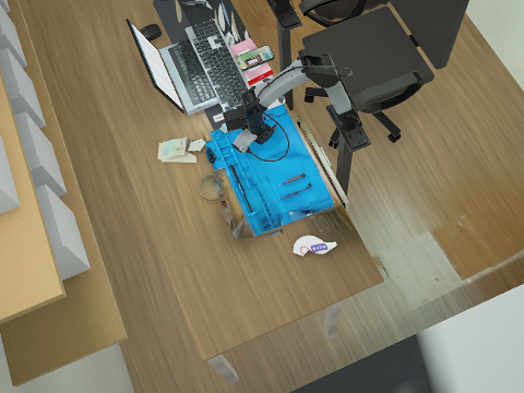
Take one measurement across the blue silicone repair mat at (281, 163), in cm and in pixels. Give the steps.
True size ~ 30.4 cm
Edge pixels: (233, 189), (307, 150)
Size in the image = sqrt((307 - 233)**2 + (189 - 150)**2) = 84 px
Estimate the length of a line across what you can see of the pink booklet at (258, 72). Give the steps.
True size ~ 10.4 cm
Edge pixels: (245, 79), (269, 67)
Size in the image = sqrt((269 - 245)**2 + (79 - 67)**2) = 27 px
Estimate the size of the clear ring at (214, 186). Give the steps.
True size ~ 11.2 cm
Edge pixels: (197, 186), (229, 186)
Size in the image = 229 - 197 = 32 px
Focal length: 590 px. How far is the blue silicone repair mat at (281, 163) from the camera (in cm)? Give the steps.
Distance = focal length * true size / size in the image = 590 * 30.4 / 84 = 213.5 cm
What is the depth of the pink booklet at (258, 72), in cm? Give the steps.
Distance = focal length * true size / size in the image = 590 * 10.4 / 27 = 227.3 cm
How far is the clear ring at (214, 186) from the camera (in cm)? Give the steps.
Distance = focal length * true size / size in the image = 590 * 11.2 / 32 = 206.5 cm
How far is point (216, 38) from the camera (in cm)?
232.0
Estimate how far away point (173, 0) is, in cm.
245.7
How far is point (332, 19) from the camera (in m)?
3.241
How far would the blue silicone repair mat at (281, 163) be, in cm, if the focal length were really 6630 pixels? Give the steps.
Distance = focal length * true size / size in the image = 6630 * 30.4 / 84 = 2399.4 cm
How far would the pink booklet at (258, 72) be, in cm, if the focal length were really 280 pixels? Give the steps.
Distance = focal length * true size / size in the image = 280 * 10.4 / 27 = 107.9 cm
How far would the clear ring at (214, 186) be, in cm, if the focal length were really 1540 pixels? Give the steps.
Distance = focal length * true size / size in the image = 1540 * 11.2 / 32 = 539.0 cm
